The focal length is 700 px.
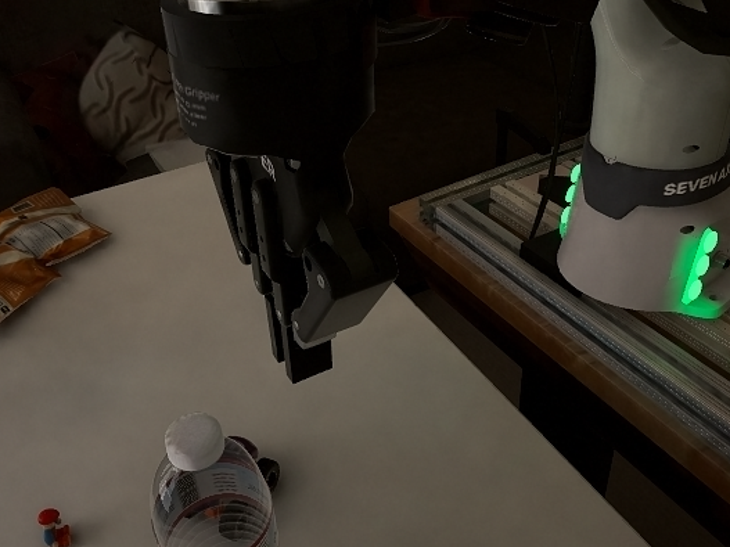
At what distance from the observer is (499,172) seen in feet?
3.094

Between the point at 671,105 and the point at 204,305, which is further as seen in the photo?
the point at 204,305

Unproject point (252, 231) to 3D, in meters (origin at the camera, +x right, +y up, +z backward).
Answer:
(-0.049, 0.018, -0.294)

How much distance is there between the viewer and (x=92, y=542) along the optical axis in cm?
50.8

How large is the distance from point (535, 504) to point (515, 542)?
0.035m

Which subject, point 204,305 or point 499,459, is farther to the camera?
point 204,305

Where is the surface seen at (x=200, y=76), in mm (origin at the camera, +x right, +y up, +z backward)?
(-55, 66, -225)

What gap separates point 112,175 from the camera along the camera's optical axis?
1559 millimetres

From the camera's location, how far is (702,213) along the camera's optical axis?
64.7 centimetres

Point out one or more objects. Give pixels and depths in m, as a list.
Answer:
- clear water bottle (225, 508): 0.340 m

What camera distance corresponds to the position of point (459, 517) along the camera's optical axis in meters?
0.526

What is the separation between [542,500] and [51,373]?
1.459ft

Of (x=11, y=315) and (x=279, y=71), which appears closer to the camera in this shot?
(x=279, y=71)

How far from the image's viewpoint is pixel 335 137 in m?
0.240

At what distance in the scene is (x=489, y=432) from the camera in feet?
1.927

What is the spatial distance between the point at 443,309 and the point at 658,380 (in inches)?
47.89

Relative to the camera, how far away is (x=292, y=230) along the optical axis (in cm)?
25.9

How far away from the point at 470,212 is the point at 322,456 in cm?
40.4
